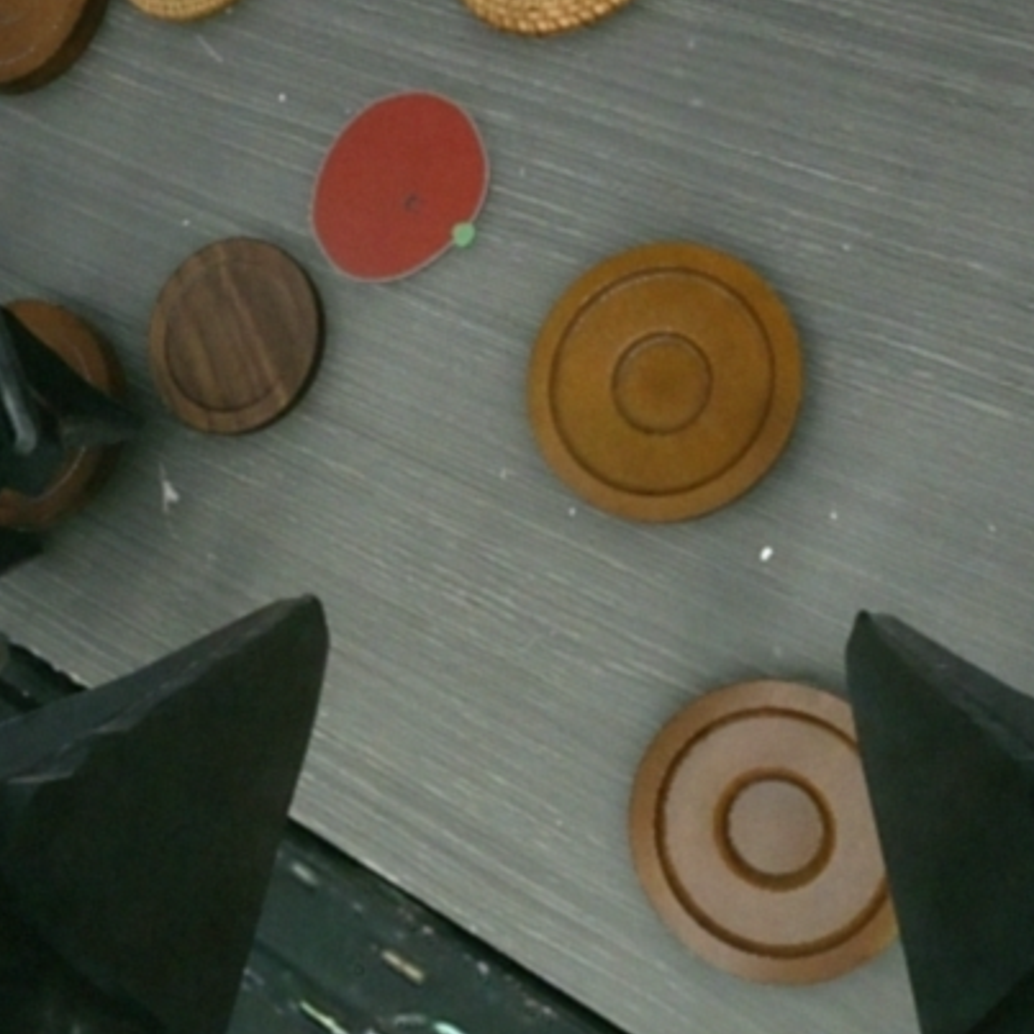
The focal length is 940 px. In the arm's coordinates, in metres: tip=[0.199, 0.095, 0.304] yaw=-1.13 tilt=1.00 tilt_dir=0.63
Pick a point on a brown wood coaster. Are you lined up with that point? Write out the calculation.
Brown wood coaster: pixel (652, 329)
Going straight down, the gripper lands at: (768, 605)
Error right in the picture ≈ -0.043 m
Error up in the picture ≈ 0.108 m
Picture right, in the arm's axes = (cos(yaw), sin(yaw)) = (cos(-1.13), sin(-1.13)) = (0.427, -0.904)
Picture up, in the arm's axes = (-sin(yaw), cos(yaw)) = (0.904, 0.427)
Move = error right × picture right + error up × picture up = -0.043 × (0.427, -0.904) + 0.108 × (0.904, 0.427) = (0.079, 0.085) m
New position = tip + move = (0.199, 0.095) + (0.079, 0.085) = (0.278, 0.180) m
Length of the move = √(0.079² + 0.085²) = 0.116 m
Lined up (within 0.02 m)? 0.116 ≥ 0.02, so no
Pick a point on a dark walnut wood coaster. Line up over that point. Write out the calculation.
Dark walnut wood coaster: pixel (203, 339)
Going straight down, the gripper lands at: (768, 605)
Error right in the picture ≈ -0.254 m
Error up in the picture ≈ 0.120 m
Picture right, in the arm's axes = (cos(yaw), sin(yaw)) = (cos(-1.13), sin(-1.13)) = (0.427, -0.904)
Picture up, in the arm's axes = (-sin(yaw), cos(yaw)) = (0.904, 0.427)
Move = error right × picture right + error up × picture up = -0.254 × (0.427, -0.904) + 0.120 × (0.904, 0.427) = (0.000, 0.281) m
New position = tip + move = (0.199, 0.095) + (0.000, 0.281) = (0.199, 0.376) m
Length of the move = √(0.000² + 0.281²) = 0.281 m
Lined up before the move (within 0.02 m)? 0.281 ≥ 0.02, so no
